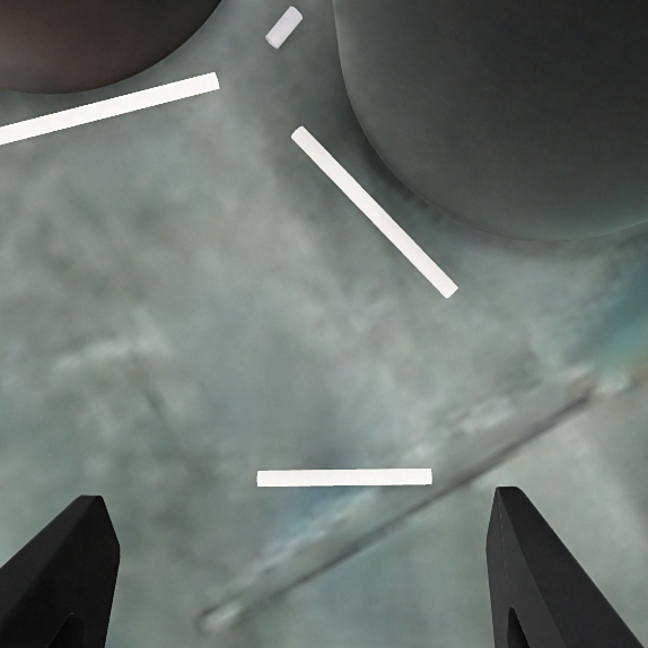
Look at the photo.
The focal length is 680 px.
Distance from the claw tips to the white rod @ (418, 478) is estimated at 59 millimetres.
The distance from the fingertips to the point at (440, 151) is 60 millimetres.
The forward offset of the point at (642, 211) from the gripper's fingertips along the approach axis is 34 millimetres.
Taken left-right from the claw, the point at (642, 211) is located 53 millimetres right.
